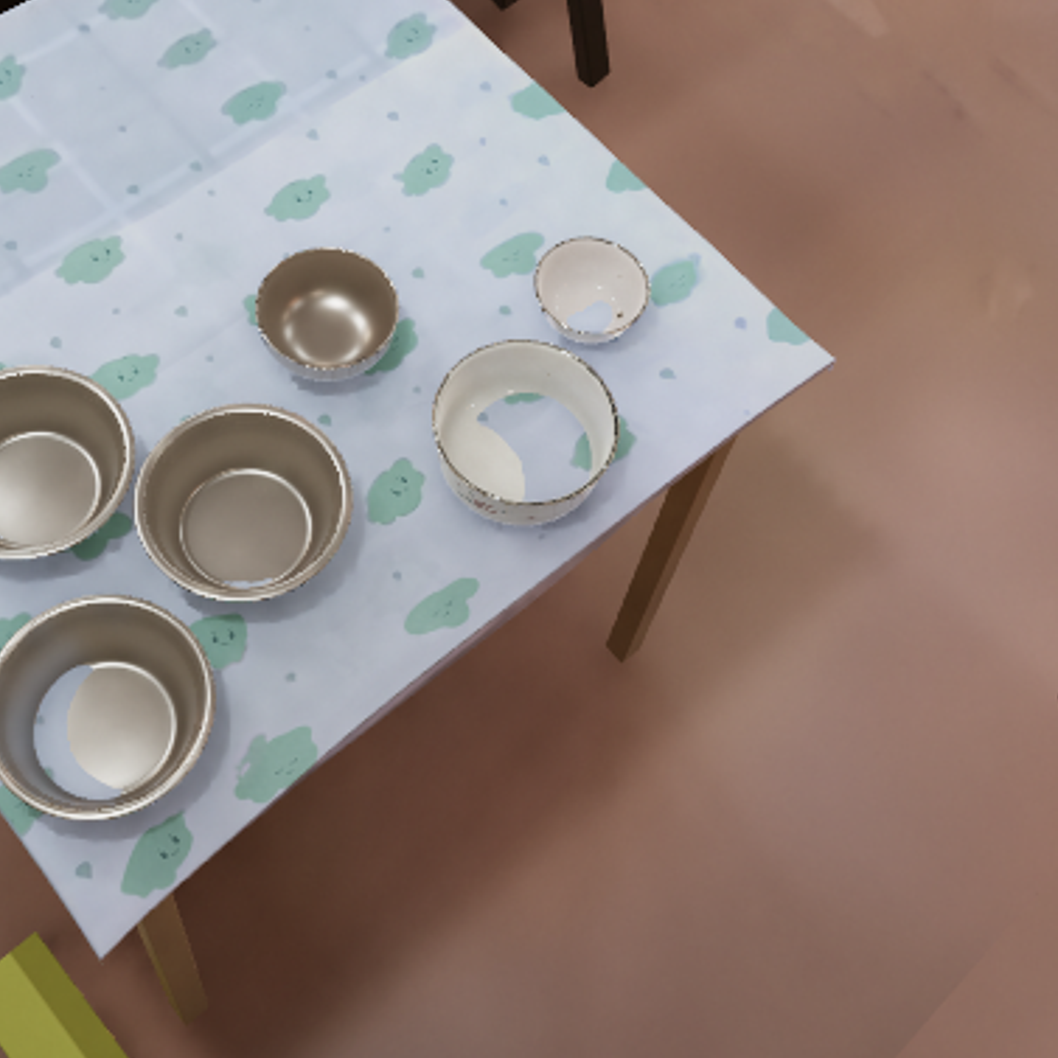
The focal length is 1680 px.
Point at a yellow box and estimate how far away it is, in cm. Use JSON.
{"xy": [43, 1045], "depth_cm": 159.4}
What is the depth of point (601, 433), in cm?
149.3
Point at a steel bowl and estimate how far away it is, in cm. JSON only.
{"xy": [51, 481], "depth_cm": 145.9}
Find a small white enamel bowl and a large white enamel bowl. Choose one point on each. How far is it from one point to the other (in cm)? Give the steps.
Small white enamel bowl: at (576, 265), depth ≈ 159.7 cm
Large white enamel bowl: at (467, 388), depth ≈ 151.4 cm
Difference in the image plane ≈ 15.4 cm
Depth difference = 159.7 - 151.4 = 8.3 cm
Straight-line distance = √(difference in the image plane² + depth difference²) = √(15.4² + 8.3²) = 17.5 cm
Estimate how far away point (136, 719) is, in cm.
135.3
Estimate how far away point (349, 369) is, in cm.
148.2
